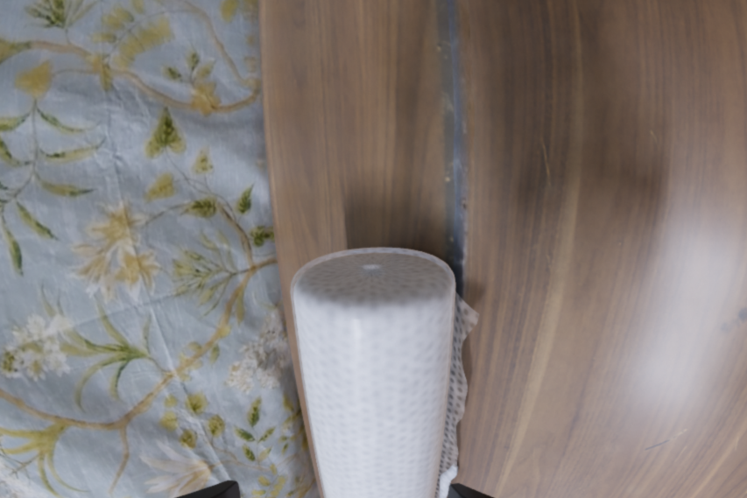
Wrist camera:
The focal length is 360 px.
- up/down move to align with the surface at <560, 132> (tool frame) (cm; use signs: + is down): -17
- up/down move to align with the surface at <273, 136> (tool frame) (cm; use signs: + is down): -23
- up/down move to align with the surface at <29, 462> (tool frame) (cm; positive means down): 15
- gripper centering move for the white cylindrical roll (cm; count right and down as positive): [3, -1]
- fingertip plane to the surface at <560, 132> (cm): 7
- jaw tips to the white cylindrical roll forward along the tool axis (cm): 10
